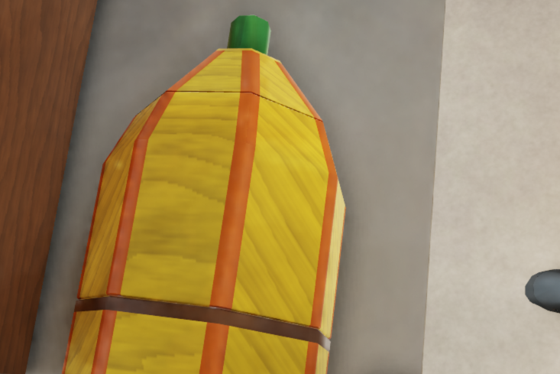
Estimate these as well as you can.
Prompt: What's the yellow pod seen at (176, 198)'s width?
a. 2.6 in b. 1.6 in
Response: b

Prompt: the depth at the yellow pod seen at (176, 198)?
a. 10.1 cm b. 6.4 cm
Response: a

